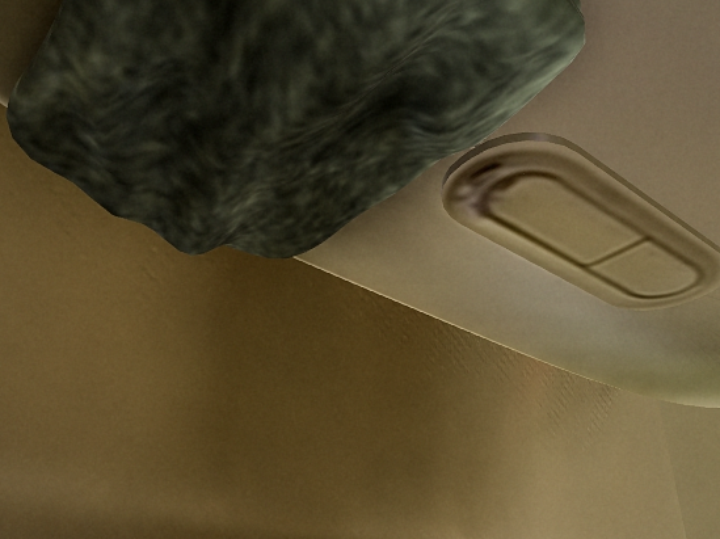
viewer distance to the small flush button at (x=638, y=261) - 22.3 cm
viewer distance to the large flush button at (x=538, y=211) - 20.2 cm
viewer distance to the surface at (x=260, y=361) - 35.8 cm
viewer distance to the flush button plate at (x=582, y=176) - 18.7 cm
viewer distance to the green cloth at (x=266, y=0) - 12.9 cm
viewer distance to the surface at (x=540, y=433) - 49.1 cm
